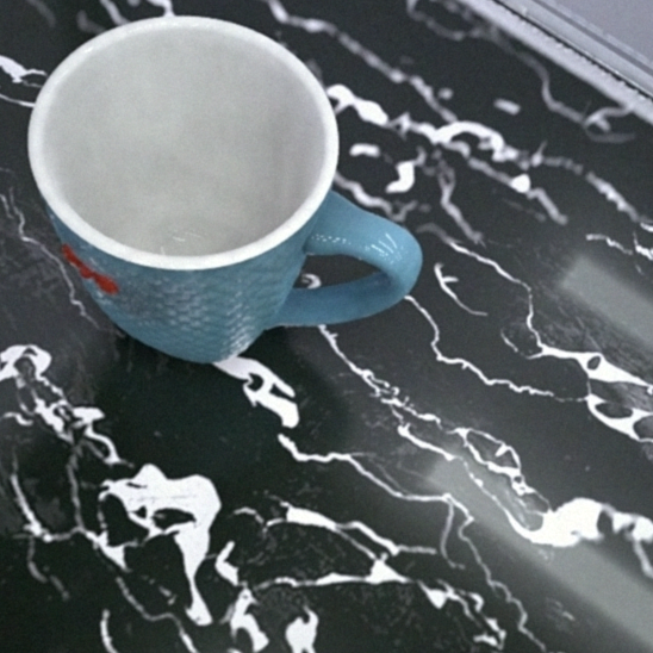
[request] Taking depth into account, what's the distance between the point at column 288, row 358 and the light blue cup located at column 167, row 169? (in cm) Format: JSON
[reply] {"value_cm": 8.2}
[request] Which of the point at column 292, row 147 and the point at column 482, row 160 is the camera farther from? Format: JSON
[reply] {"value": "point at column 482, row 160"}
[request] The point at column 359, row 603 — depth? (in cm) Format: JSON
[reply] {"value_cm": 29.4}
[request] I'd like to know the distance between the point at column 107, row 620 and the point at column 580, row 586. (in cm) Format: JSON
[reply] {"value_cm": 16.2}
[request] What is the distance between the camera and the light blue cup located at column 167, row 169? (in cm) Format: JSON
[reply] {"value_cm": 30.9}
